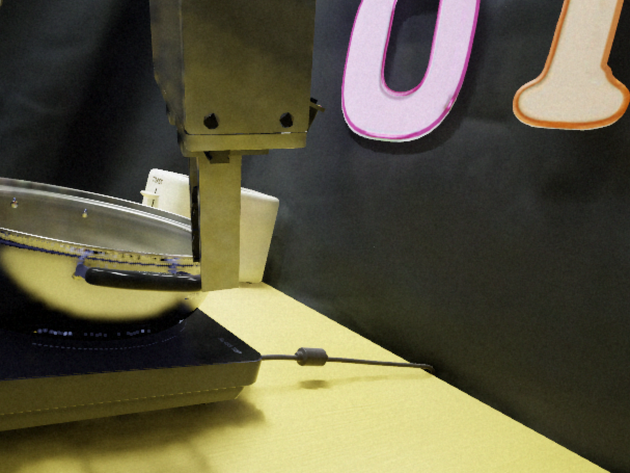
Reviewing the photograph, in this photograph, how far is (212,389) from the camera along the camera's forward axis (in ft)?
1.365

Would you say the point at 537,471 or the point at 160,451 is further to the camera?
the point at 537,471

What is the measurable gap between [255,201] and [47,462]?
2.011ft

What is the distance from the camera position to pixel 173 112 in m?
0.205

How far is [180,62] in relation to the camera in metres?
0.168

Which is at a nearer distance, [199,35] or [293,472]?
[199,35]

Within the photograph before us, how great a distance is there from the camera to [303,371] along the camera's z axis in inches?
23.27

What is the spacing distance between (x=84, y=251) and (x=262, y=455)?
208 mm

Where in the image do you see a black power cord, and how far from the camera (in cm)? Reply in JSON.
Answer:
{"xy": [305, 356], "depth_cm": 54.4}

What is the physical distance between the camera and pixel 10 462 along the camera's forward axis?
12.47 inches

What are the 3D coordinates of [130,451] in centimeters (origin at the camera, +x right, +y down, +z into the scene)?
(-13.2, 15.3, 35.9)

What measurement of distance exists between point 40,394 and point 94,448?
59mm

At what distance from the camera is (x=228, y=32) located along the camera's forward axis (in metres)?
0.160

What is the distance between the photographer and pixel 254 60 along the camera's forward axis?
166mm

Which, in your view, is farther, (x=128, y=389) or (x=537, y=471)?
(x=537, y=471)

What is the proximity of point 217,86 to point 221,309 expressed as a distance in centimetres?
61.2

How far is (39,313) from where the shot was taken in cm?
34.5

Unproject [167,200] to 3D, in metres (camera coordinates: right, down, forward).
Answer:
(-0.237, -0.059, 0.806)
